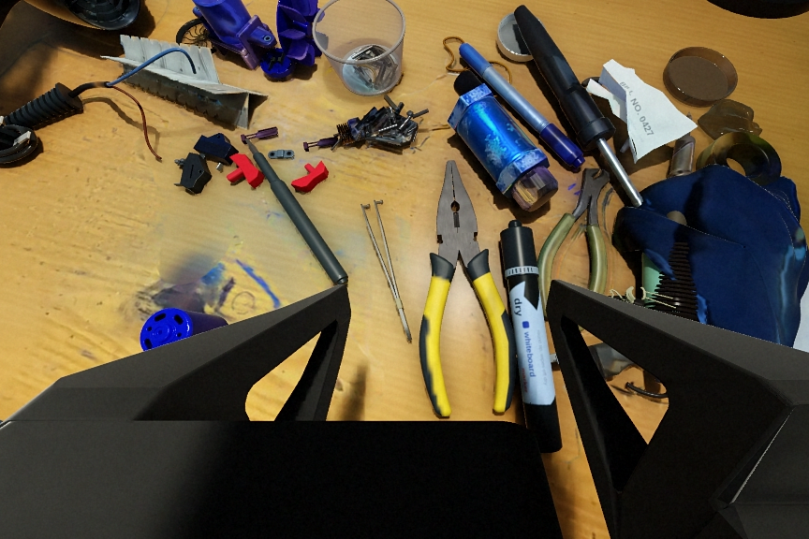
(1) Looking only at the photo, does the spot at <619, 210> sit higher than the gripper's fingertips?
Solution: Yes.
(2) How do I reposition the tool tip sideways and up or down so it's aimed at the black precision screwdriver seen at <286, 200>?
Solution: Correction is 10.7 cm to the left and 0.2 cm up.
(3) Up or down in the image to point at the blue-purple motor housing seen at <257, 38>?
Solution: Shift up.
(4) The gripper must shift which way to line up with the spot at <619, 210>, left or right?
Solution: Right for the spot at <619, 210>.
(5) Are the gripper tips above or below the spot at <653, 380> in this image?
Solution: The gripper tips appear above the spot at <653, 380> in the image.
